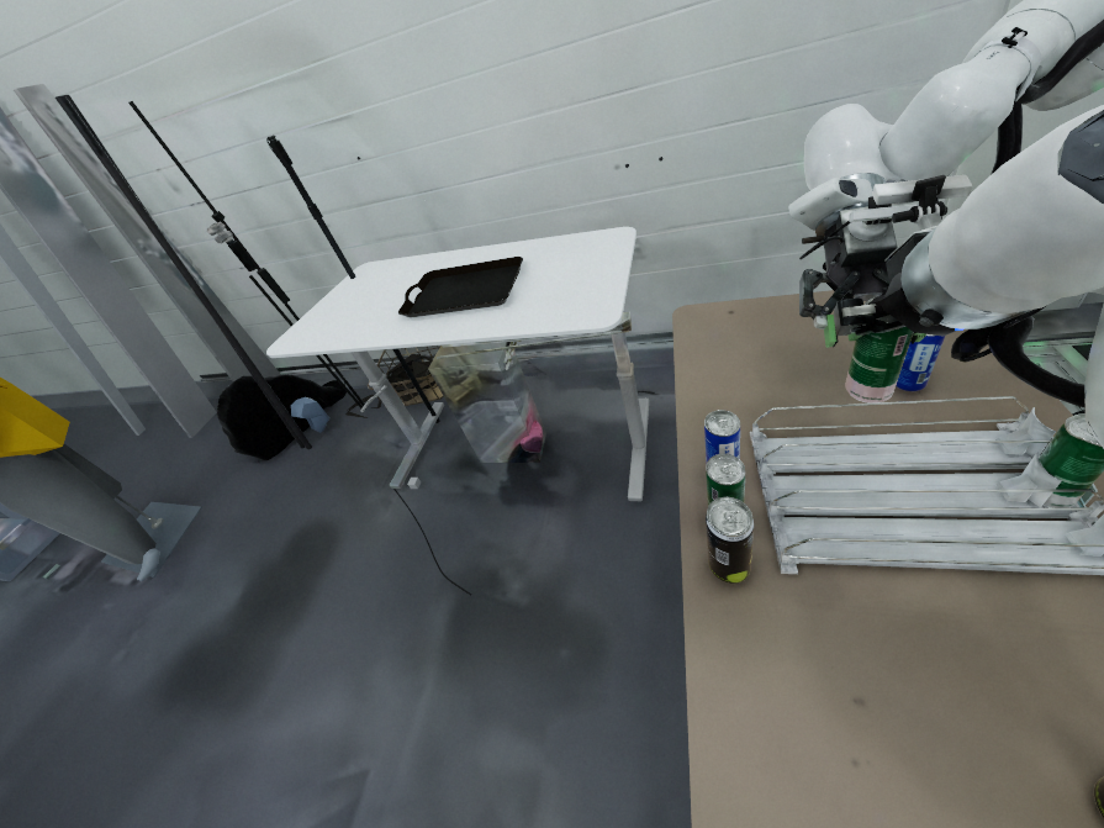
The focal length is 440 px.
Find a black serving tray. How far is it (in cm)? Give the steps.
Pixel: (492, 285)
Edges: (404, 297), (515, 279)
Size in pixels = √((515 - 404)² + (297 - 279)²) = 112 px
Actual size ≈ 39.0 cm
Distance = focal length × actual size / size in pixels = 440 × 39.0 / 112 = 153.2 cm
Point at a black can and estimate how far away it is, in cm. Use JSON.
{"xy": [725, 520], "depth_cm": 56.1}
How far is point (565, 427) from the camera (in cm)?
215.7
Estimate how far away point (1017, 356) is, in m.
0.353
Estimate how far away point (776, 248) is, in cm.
202.3
